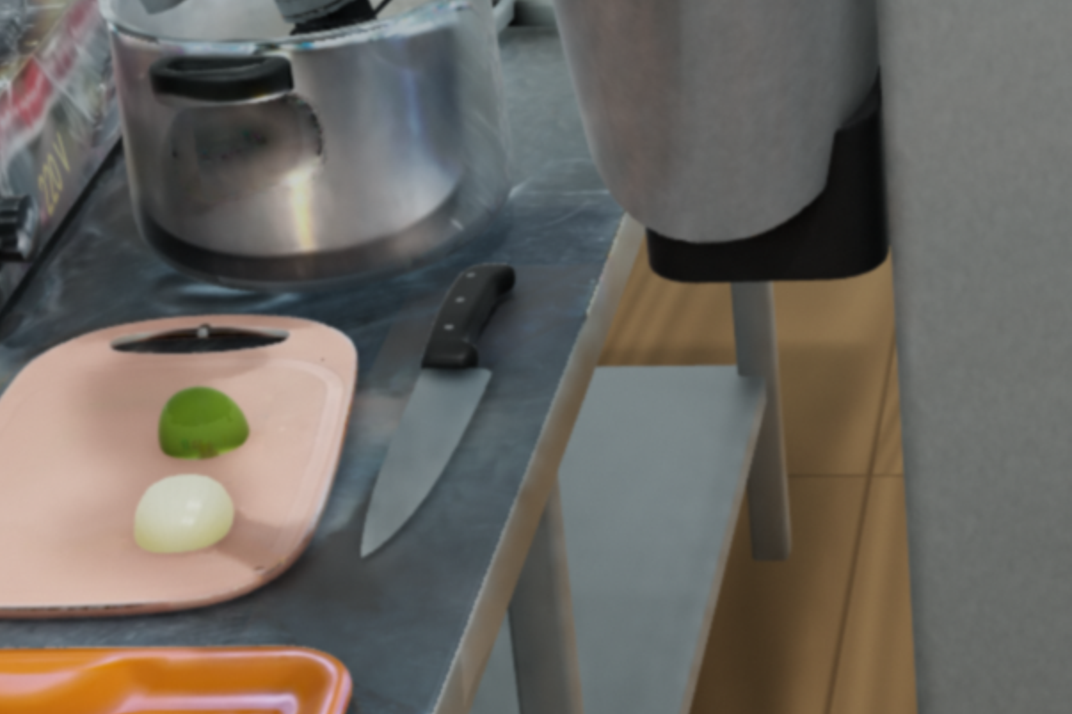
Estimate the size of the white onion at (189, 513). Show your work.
True span ≈ 5.1 cm
Edges: (135, 513), (232, 513)
Apparent span = 232 - 135 = 97 px
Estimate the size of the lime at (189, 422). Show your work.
True span ≈ 5.1 cm
Edges: (158, 422), (248, 422)
Apparent span = 248 - 158 = 90 px
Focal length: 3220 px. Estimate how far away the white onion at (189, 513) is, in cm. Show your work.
Depth = focal length × true span / apparent span = 3220 × 5.1 / 97 = 169.3 cm
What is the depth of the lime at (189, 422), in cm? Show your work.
Depth = focal length × true span / apparent span = 3220 × 5.1 / 90 = 182.5 cm
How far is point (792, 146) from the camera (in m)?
1.698
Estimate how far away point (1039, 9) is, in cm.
166.0
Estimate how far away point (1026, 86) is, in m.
1.681
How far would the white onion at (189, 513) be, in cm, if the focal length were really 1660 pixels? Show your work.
Depth = focal length × true span / apparent span = 1660 × 5.1 / 97 = 87.3 cm
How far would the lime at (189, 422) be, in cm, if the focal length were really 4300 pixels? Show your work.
Depth = focal length × true span / apparent span = 4300 × 5.1 / 90 = 243.7 cm
